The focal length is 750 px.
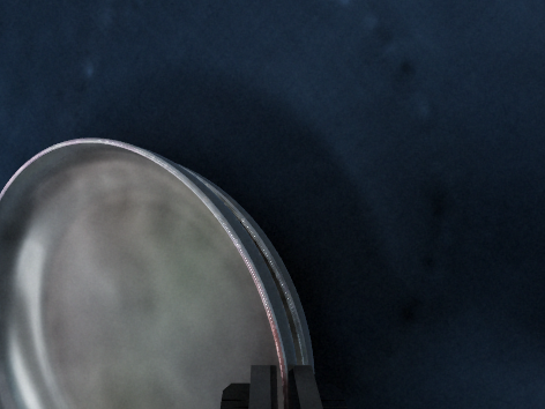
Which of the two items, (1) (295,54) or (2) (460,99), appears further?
(1) (295,54)

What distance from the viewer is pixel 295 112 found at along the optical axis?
224 millimetres

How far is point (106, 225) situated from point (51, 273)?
0.119ft

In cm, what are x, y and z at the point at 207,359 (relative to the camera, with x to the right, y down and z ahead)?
(-2.0, 4.7, 22.6)

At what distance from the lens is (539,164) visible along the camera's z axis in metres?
0.191

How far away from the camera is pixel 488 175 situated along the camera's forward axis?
0.198m

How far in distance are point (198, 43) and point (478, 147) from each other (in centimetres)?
9.5

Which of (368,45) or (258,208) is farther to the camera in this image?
(258,208)

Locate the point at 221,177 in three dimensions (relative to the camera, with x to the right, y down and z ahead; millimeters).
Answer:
(-17, -9, 241)

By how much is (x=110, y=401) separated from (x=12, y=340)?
0.047 metres

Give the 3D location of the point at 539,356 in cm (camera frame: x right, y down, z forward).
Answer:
(7.0, 4.0, 19.6)

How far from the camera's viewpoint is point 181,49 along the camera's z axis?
243 mm

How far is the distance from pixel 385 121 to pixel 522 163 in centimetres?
3.9

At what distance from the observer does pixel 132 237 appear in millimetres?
238

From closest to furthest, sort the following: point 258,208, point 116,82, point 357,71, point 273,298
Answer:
point 273,298 → point 357,71 → point 258,208 → point 116,82

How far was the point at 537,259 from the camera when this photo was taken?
194mm

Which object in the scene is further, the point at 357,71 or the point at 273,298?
the point at 357,71

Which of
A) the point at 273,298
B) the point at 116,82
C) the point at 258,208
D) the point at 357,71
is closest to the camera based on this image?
the point at 273,298

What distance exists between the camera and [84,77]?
0.871ft

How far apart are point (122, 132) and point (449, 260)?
121 mm

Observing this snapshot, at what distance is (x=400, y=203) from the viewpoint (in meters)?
0.211

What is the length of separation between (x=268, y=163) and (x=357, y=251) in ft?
0.128

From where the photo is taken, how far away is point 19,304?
27.1 cm
